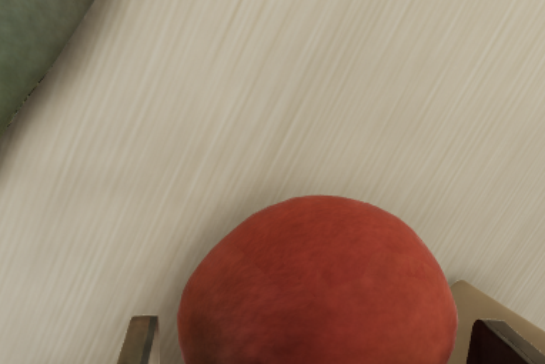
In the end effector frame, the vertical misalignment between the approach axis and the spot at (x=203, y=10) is 8.8 cm up.
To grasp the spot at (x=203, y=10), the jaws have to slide left.
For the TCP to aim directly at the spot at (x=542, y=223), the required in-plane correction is 10.6 cm right and 1.4 cm up.
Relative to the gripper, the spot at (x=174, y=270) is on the left.
